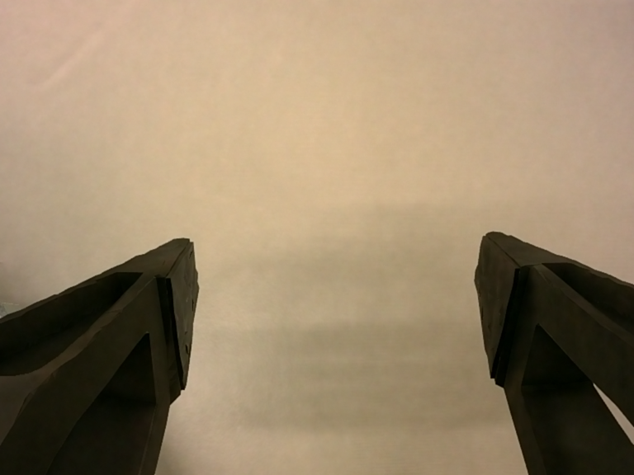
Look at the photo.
- end effector lateral offset to the surface at (223, 455): Left by 5.5 cm
- the surface at (262, 188) lateral position vs fingertips: Left by 3.5 cm
- the surface at (87, 222) L/R of the gripper: Left
